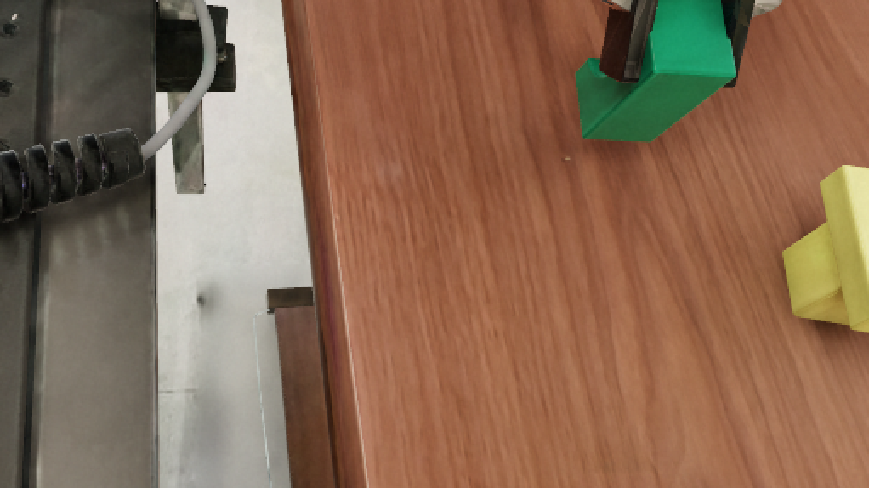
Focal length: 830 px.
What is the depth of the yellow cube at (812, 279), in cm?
31.5
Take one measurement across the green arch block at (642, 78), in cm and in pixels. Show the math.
Physical size ≈ 6.7 cm
Edge pixels: (580, 127), (722, 17)
Size in pixels = sqrt((722 - 580)^2 + (127 - 17)^2) = 180 px
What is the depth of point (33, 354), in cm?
26.0
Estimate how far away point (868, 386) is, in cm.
31.9
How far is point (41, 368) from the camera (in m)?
0.261
